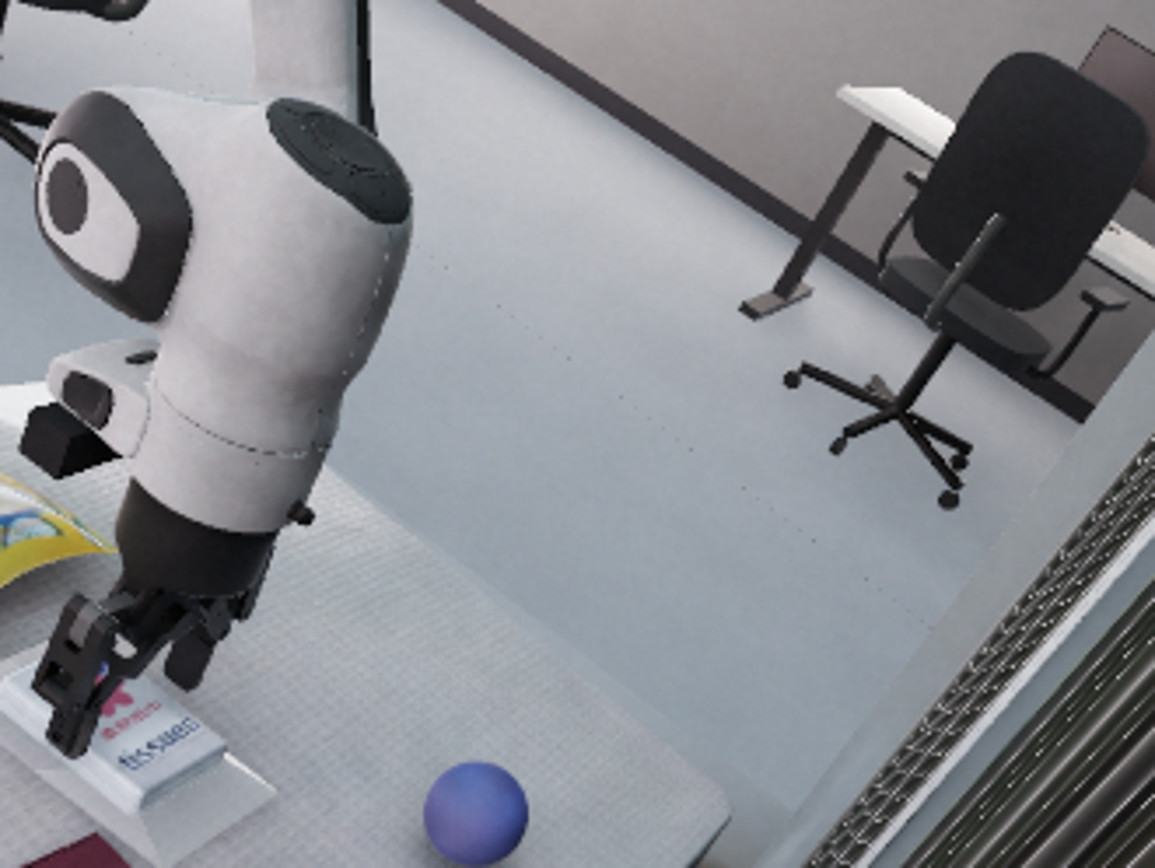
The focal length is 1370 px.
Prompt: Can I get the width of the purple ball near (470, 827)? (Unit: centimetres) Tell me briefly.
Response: The purple ball near (470, 827) measures 6.0 cm across.

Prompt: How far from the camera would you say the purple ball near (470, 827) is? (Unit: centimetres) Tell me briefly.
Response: The distance from the camera to the purple ball near (470, 827) is 77.1 cm.

